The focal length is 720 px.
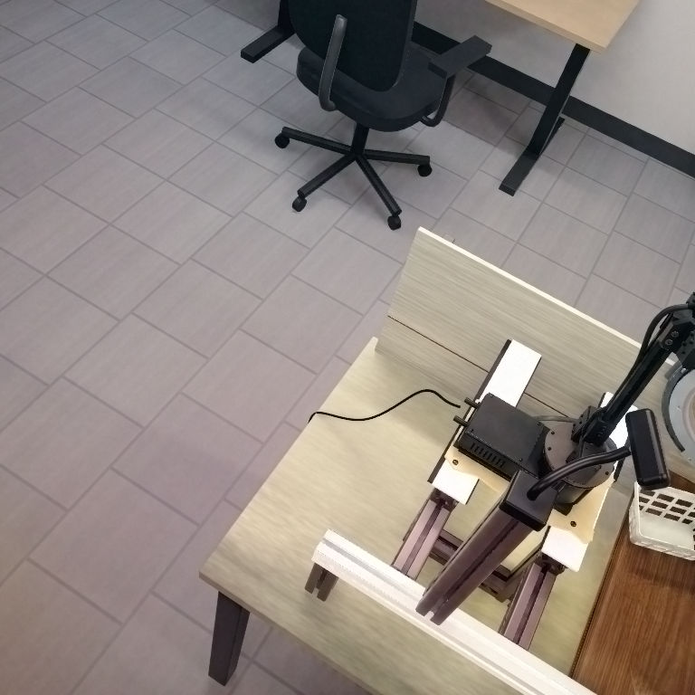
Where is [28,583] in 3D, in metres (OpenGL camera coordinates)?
(-0.780, -0.576, -1.768)

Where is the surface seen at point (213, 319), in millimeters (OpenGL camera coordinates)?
(-436, 89, -2345)

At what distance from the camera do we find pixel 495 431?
104.1 cm

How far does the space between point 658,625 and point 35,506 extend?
1.508 metres

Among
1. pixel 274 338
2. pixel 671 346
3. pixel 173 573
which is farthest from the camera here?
pixel 274 338

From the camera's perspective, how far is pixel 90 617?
1.747 meters

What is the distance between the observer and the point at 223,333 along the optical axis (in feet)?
7.613

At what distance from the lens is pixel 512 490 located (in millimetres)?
711

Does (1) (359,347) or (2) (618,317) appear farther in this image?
(2) (618,317)

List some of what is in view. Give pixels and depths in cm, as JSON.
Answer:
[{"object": "white plastic basket", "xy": [669, 530], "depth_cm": 117.1}]

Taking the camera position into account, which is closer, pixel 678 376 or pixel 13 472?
pixel 678 376

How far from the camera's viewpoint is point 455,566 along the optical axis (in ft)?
2.770

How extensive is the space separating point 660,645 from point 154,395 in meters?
1.524

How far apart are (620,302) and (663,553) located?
5.751ft

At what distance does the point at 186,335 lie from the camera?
2.290 meters

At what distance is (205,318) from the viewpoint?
7.690 ft

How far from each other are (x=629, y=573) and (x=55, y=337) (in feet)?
5.741

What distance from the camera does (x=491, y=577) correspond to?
1.166m
